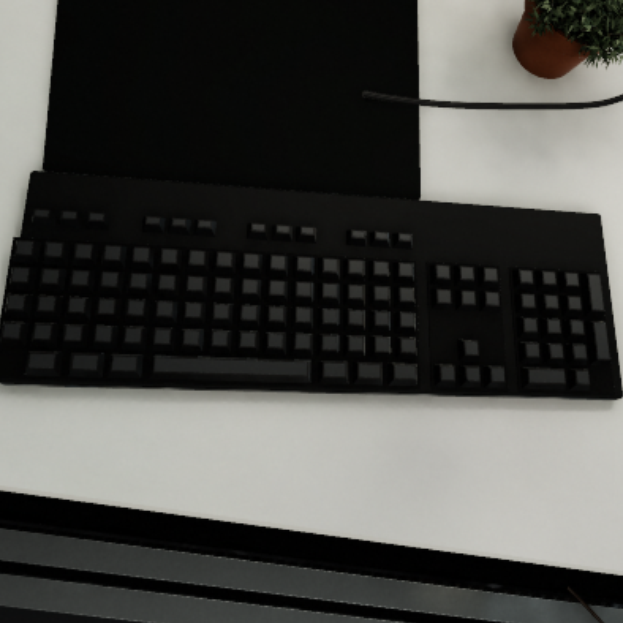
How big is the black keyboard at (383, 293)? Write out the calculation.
Real size ≈ 44.9 cm
Edge pixels: (6, 277), (611, 303)
Apparent size = √((611 - 6)² + (303 - 277)²) = 606 px
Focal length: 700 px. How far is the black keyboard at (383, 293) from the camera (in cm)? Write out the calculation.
Depth = focal length × real size / apparent size = 700 × 44.9 / 606 = 51.9 cm
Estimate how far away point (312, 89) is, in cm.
59.0
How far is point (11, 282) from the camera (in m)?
0.478
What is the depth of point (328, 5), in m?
0.620
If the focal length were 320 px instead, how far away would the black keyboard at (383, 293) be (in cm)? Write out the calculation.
Depth = focal length × real size / apparent size = 320 × 44.9 / 606 = 23.7 cm
